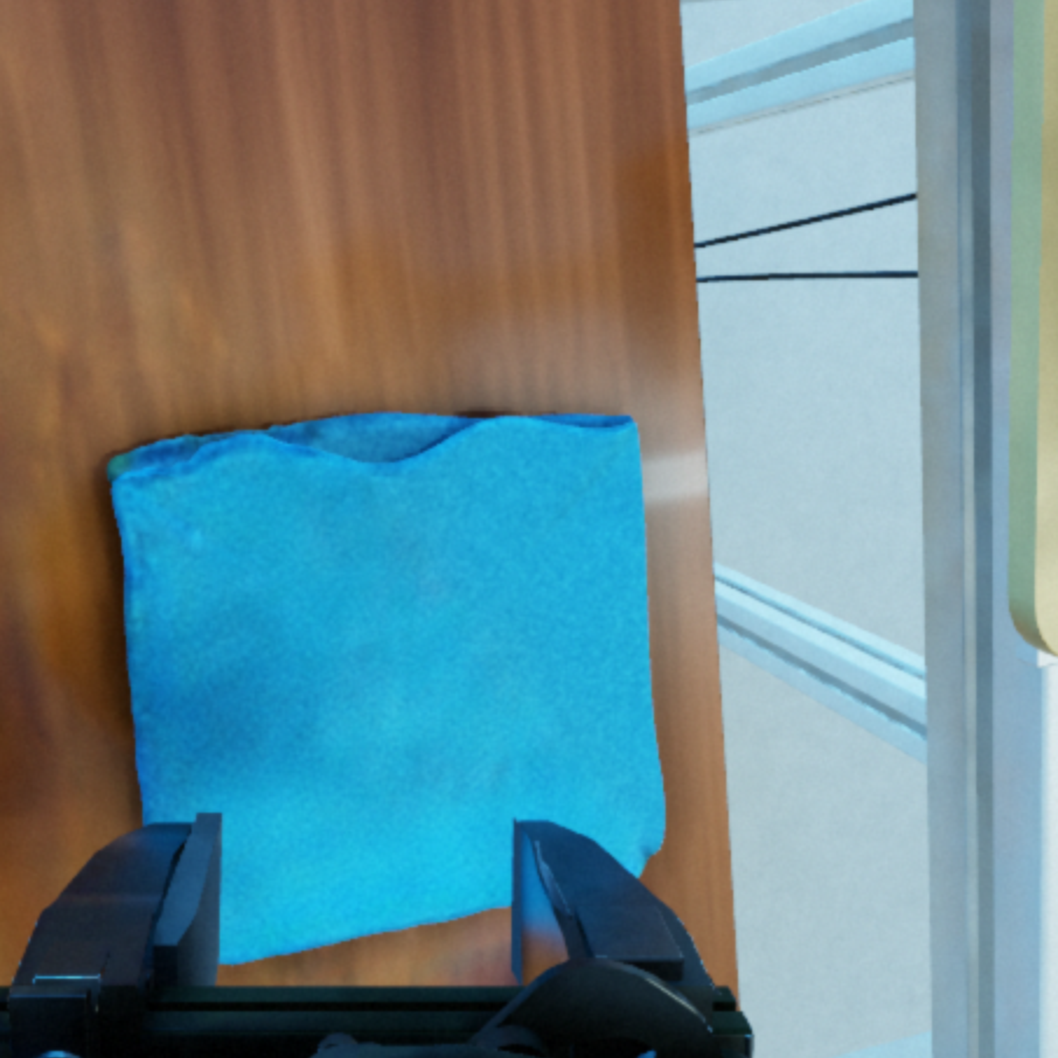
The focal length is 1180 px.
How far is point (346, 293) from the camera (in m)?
0.228
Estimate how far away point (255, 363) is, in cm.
22.7
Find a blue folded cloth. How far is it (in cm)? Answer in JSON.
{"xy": [309, 659], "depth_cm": 23.3}
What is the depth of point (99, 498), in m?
0.226
